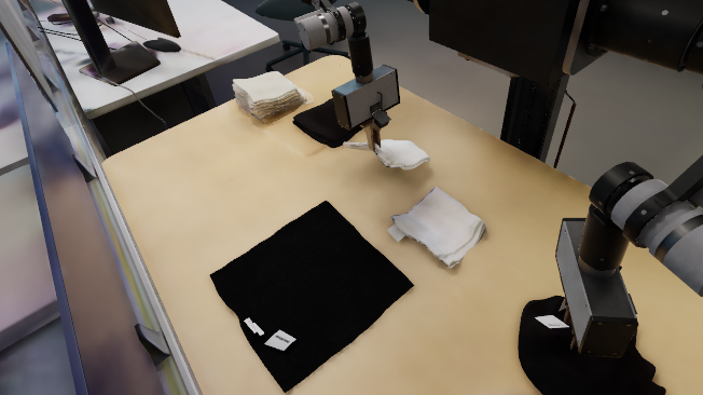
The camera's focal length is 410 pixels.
Input: How far back from the lens is the black towel seen at 322,295? Answer in a sentence.
Output: That's 0.811 m.
Input: How far do you reckon the folded white towel seen at 395,149 is from the black towel seen at 322,295? Tell me briefly.
Output: Straight line: 0.390 m.
Input: How wide is the black towel seen at 322,295? Tell me briefly.
Output: Just about 0.308 m.
